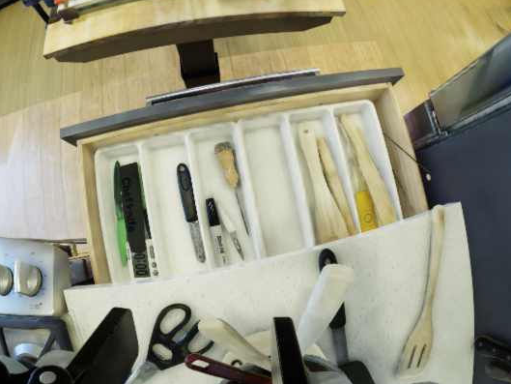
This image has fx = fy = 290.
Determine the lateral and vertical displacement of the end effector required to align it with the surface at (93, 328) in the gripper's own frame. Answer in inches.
In the end effector's frame, pointing the fingers straight at the surface at (93, 328) calls for a shift of 8.5 inches to the left and 7.9 inches down.
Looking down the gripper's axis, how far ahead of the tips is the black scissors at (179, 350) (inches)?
That'd be 9.6 inches.
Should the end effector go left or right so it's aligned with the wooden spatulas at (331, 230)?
The answer is right.
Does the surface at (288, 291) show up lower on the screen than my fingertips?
Nope.
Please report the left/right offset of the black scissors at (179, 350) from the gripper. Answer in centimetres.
7.7 centimetres to the left or so.
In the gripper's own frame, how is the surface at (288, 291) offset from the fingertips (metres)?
The TCP reaches the surface at (288, 291) after a tool-frame translation of 0.076 metres to the right, 0.128 metres down and 0.281 metres forward.
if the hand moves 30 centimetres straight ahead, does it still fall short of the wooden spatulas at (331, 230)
yep
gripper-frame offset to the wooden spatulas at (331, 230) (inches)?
It's 6.8 inches to the right, 3.0 inches down and 16.1 inches forward.
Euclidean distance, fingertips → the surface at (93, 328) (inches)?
About 15.3 inches straight-line.
